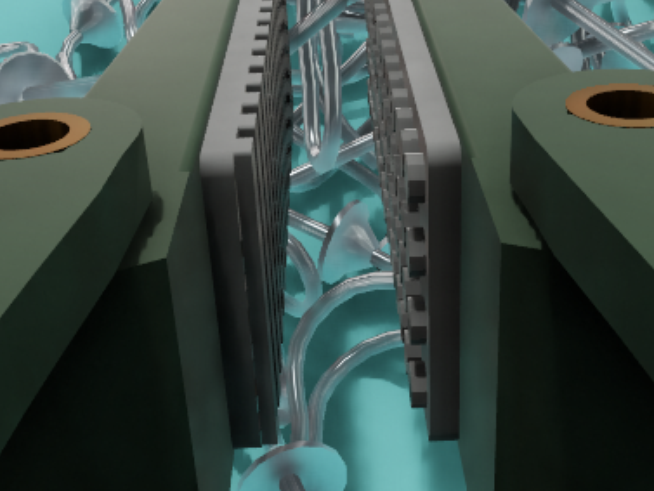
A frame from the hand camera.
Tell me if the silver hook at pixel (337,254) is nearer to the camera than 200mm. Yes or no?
yes
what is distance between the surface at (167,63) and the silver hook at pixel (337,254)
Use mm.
It comes to 72mm.
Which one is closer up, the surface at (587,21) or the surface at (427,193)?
It's the surface at (427,193).
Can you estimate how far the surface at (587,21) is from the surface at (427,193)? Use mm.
Approximately 83mm.
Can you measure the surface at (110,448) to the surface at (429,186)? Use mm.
My estimate is 23mm.
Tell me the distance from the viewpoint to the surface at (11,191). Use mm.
Close to 43mm.
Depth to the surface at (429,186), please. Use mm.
Roughly 60mm from the viewpoint.
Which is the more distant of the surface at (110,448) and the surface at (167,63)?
Probably the surface at (167,63).
